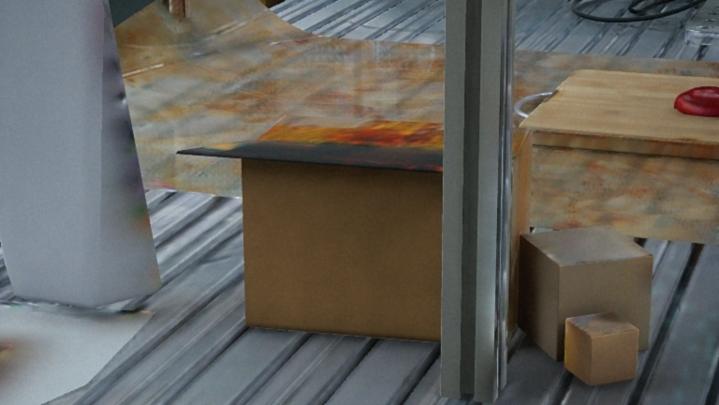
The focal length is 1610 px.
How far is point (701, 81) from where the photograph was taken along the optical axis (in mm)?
1522

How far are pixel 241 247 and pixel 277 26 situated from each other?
71.9cm

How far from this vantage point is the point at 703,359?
919 mm

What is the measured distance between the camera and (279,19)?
1.816m

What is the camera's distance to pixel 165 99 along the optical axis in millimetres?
1508

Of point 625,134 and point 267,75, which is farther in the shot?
point 267,75

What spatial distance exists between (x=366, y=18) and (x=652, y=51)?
36.8cm

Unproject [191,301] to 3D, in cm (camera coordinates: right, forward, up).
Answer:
(-10.6, 101.2, -6.2)

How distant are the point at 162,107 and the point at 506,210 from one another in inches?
27.32

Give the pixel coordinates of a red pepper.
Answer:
(697,106)

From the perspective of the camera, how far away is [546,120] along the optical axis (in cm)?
138.0

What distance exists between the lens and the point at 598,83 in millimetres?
1512

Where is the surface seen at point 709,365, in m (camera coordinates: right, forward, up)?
(0.198, 0.911, -0.092)

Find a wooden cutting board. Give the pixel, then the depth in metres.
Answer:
(621,100), 1.448 metres

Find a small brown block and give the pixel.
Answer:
(592, 360)

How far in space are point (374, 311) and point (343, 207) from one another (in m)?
0.065

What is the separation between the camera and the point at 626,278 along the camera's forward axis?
91.2cm

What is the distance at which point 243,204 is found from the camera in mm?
943

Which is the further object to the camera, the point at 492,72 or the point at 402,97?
the point at 402,97

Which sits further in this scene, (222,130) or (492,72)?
(222,130)
